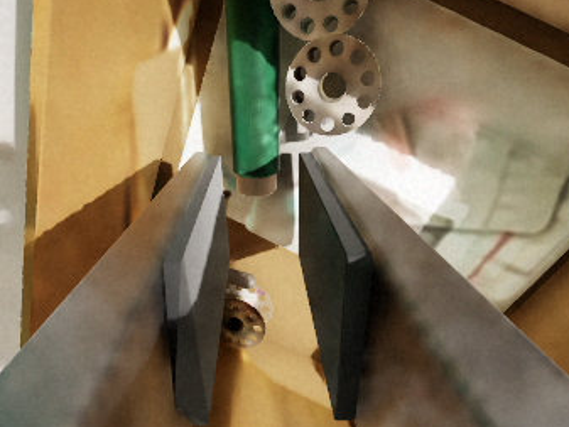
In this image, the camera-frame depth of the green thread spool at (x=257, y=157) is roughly 9.0 centimeters.
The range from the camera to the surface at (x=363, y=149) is 9.5 centimeters.
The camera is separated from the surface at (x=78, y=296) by 3.2 centimeters.
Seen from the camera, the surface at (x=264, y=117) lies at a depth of 8.7 centimeters.
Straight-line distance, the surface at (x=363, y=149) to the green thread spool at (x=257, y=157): 2.8 centimeters.
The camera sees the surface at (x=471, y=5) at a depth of 8.4 centimeters.
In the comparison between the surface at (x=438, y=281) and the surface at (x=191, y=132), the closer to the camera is the surface at (x=438, y=281).
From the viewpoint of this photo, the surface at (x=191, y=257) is 4.6 centimeters away.
